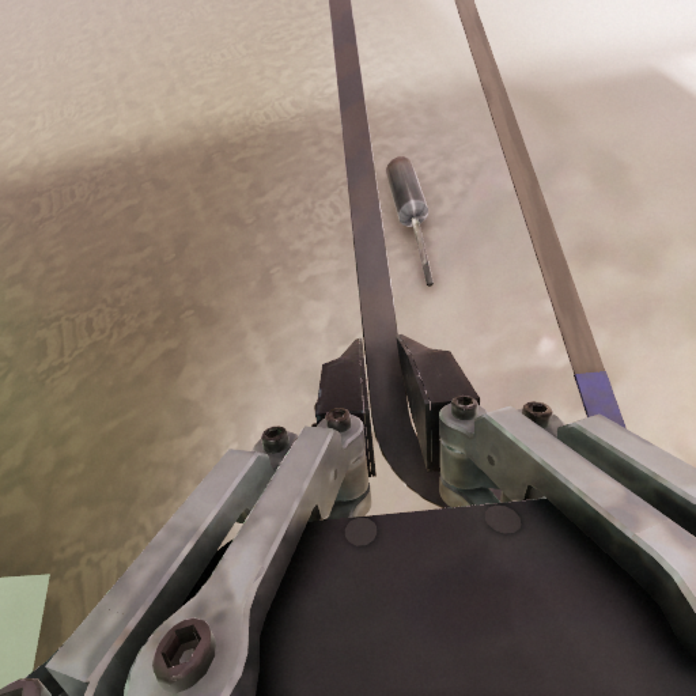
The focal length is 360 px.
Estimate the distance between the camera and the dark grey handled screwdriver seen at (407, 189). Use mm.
326 mm

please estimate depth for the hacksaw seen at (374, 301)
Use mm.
141 mm

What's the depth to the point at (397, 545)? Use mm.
48 mm

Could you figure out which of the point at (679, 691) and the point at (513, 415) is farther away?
The point at (513, 415)

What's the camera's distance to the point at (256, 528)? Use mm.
45 mm

